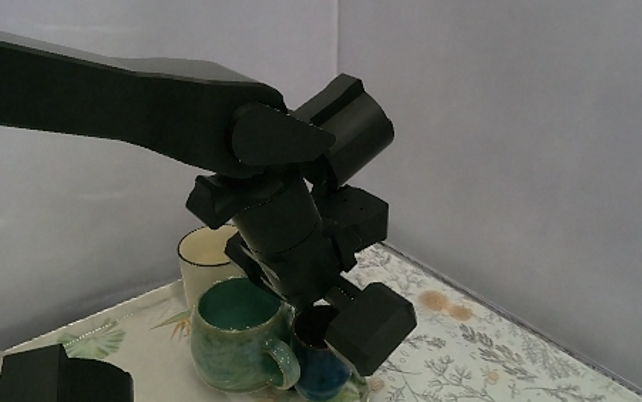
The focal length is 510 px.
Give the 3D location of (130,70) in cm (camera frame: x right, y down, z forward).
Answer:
(-9.0, -6.2, 25.2)

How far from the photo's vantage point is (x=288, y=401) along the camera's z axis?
1.746ft

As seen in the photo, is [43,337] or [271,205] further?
[43,337]

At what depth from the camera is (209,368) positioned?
20.29 inches

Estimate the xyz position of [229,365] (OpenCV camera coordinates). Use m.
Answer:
(-0.087, 0.160, 0.507)

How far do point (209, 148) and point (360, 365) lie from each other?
0.593 ft

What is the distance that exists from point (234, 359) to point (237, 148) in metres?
0.290

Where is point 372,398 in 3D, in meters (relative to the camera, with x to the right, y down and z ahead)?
(0.055, 0.209, 0.537)

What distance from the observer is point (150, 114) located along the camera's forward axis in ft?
0.869

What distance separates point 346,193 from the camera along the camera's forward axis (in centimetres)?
43.9

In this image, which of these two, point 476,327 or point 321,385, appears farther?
point 476,327

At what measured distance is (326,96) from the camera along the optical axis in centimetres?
35.8

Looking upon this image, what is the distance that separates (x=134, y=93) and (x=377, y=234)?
0.748 ft

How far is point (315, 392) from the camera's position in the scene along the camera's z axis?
1.679 ft

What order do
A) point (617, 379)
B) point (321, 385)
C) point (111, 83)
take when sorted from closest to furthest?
point (111, 83), point (321, 385), point (617, 379)

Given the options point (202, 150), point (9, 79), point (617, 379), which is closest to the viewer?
point (9, 79)

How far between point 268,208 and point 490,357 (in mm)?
386

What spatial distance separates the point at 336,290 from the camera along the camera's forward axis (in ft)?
1.302

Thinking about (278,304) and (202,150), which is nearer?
(202,150)

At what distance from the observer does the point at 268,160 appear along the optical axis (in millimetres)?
299

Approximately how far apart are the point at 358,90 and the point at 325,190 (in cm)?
10.1

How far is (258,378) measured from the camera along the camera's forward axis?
0.519 m
